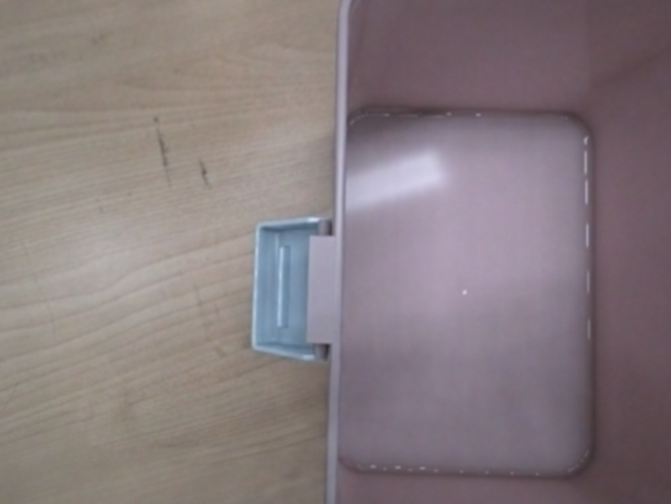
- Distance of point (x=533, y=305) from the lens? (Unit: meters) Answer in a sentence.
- Seen from the camera, point (x=533, y=305) lies at a depth of 0.260 m.
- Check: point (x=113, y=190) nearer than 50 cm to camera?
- Yes.
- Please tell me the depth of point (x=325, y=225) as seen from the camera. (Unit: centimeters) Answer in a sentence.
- The distance between the lens and point (x=325, y=225) is 14.3 cm.
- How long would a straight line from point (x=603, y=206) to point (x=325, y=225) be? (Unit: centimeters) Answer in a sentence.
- From point (x=603, y=206) to point (x=325, y=225) it is 18.5 cm.
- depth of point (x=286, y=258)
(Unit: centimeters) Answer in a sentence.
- From the lens, point (x=286, y=258) is about 15.9 cm away.
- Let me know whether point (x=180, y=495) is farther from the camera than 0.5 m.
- No.
